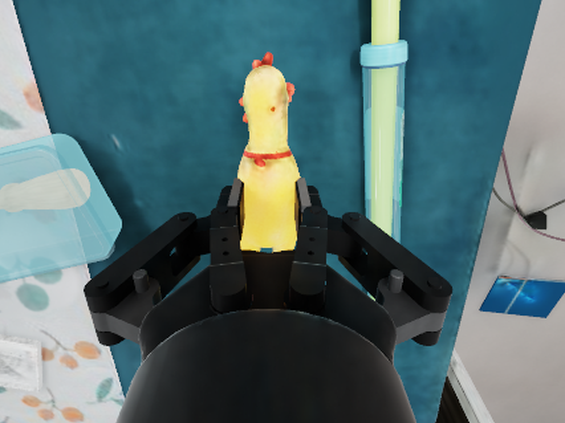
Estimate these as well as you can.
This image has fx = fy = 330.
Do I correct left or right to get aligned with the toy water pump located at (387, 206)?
right
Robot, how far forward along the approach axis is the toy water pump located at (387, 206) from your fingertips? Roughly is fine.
approx. 0.04 m
